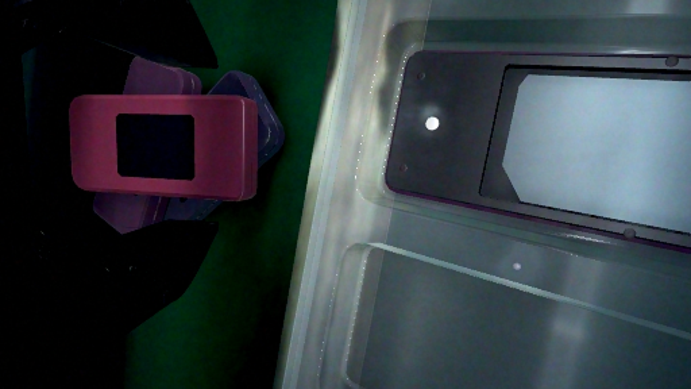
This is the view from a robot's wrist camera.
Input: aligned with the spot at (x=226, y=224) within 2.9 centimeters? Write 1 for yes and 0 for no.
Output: 0
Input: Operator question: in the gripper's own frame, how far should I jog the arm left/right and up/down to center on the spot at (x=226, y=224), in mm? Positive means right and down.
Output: [-8, 49]
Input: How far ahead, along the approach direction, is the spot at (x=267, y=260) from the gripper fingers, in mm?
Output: 25
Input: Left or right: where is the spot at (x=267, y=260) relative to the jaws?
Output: right
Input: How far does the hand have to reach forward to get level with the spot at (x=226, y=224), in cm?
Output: 4
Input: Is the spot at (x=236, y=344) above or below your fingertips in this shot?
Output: below
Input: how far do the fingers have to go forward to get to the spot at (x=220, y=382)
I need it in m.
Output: 0.03
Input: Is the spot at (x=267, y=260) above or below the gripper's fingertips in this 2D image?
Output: below
